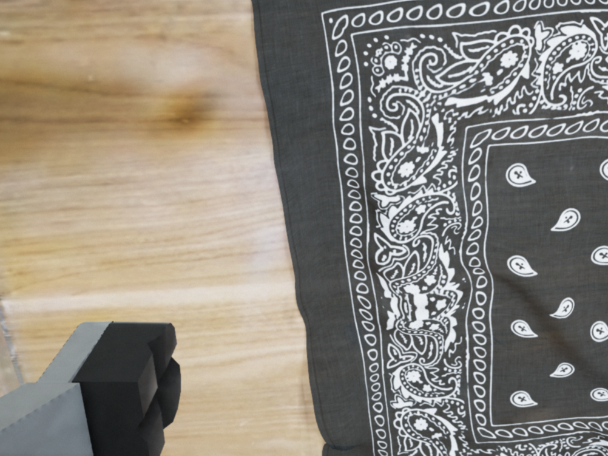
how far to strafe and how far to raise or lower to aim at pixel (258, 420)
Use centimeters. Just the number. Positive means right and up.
-9.0, -30.1
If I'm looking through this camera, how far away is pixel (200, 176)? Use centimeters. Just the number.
42.1
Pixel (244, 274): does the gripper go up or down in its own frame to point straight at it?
down
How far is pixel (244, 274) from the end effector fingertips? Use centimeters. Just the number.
35.8
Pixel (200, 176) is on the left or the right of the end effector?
left
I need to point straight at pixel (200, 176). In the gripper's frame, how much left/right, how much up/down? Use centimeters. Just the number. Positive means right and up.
-11.7, -8.5
